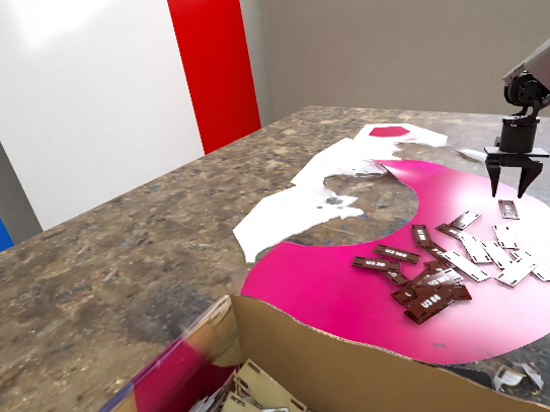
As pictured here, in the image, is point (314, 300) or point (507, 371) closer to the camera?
point (507, 371)

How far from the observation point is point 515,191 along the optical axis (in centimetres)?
85.3

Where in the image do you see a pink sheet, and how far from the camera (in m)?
(468, 324), 0.524 m

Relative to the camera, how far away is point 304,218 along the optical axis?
0.83 meters

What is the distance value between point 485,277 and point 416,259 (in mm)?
107

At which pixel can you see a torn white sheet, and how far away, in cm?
(419, 136), 125.4 cm

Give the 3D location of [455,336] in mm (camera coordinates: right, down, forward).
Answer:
(246, 179, 507)

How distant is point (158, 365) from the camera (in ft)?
1.07

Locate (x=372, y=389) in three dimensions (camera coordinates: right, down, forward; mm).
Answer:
(91, 172, 346)

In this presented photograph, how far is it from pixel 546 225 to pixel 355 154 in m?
0.55

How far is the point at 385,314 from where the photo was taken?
0.55 meters

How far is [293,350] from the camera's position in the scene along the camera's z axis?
0.39 metres

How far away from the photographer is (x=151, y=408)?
32.4cm

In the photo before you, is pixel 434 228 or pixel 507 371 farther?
pixel 434 228

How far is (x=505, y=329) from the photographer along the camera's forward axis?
1.675ft

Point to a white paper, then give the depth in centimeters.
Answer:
(280, 210), 87.2 centimeters

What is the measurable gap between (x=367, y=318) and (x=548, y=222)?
1.504ft

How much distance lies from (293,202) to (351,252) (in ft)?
0.80

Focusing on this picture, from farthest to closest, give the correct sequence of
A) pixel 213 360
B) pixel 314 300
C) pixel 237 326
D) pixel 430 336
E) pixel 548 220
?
pixel 548 220 > pixel 314 300 > pixel 430 336 > pixel 237 326 > pixel 213 360

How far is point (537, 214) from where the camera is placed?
0.76 m
